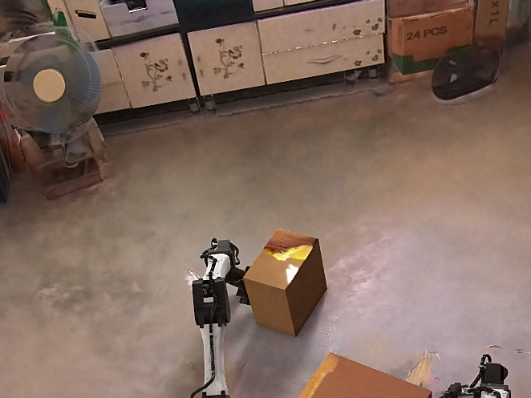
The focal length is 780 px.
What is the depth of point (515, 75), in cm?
321.2
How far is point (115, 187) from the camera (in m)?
3.08
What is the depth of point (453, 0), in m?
3.06
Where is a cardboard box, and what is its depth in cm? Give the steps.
Location: (284, 277)
Edge pixels: (258, 324), (314, 237)
Apparent size = √((314 - 258)² + (324 - 237)²) = 103 px
True size ≈ 32.9 cm
Depth = focal length · true size / apparent size = 780 · 32.9 / 103 = 249.1 cm
